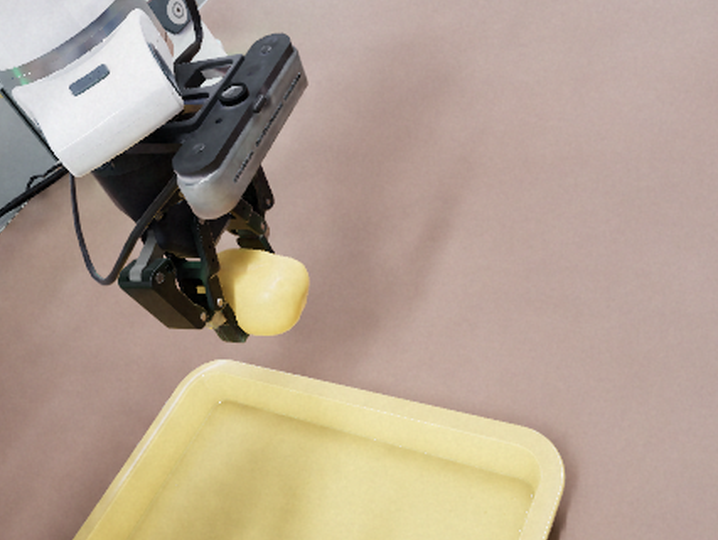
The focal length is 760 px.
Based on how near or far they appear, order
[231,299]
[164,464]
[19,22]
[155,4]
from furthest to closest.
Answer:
1. [155,4]
2. [164,464]
3. [231,299]
4. [19,22]

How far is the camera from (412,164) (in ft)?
2.60

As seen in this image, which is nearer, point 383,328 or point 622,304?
point 622,304

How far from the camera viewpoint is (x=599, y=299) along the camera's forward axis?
58.6 centimetres

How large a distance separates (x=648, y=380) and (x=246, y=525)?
302 millimetres

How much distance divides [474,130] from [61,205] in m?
0.58

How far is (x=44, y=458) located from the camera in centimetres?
69.6

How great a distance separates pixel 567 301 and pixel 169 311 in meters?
0.31

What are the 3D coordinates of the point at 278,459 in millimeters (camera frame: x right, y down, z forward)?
(-62, 146, 589)

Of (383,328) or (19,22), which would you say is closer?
(19,22)

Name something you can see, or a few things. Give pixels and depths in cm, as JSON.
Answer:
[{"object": "yellow potato", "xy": [265, 306], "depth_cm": 50.2}]

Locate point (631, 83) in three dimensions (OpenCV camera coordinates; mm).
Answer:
(263, -180, 749)

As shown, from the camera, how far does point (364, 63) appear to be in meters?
0.98

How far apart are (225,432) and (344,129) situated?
1.336 ft

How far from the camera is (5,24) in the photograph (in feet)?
1.17

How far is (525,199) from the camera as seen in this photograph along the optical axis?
69.3 cm

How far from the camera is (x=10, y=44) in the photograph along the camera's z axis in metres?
0.36

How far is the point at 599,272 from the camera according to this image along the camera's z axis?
1.983ft
